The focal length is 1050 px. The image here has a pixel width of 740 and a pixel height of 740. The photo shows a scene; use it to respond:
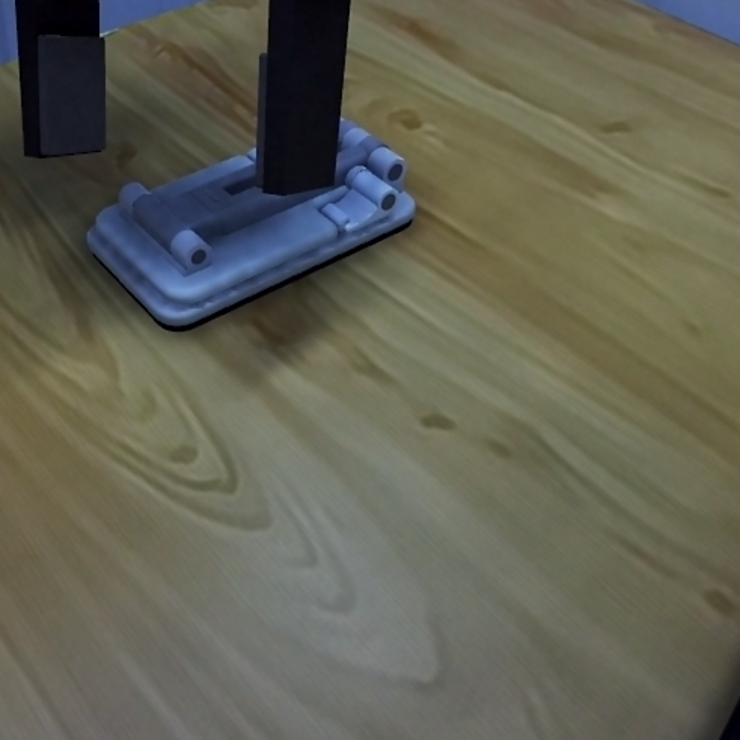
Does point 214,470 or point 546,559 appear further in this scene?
point 214,470

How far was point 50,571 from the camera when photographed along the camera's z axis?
11.17 inches

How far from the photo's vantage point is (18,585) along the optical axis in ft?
0.920

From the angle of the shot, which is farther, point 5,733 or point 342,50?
point 342,50

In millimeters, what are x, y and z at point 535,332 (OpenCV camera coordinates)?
(56, -13, 356)

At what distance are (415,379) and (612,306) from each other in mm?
78

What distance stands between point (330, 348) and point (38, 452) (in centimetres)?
9.9

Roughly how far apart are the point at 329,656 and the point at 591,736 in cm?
6.6

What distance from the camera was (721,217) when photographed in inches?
15.93

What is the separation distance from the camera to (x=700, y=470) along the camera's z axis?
0.313m

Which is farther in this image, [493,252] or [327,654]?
[493,252]

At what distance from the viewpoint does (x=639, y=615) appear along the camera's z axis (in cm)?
27.7

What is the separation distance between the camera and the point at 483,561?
28.9 cm

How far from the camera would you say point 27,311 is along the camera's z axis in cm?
36.1

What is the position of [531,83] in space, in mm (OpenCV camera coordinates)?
(73, -130, 479)

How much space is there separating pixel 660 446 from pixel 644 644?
0.228 feet

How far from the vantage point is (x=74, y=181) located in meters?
0.419
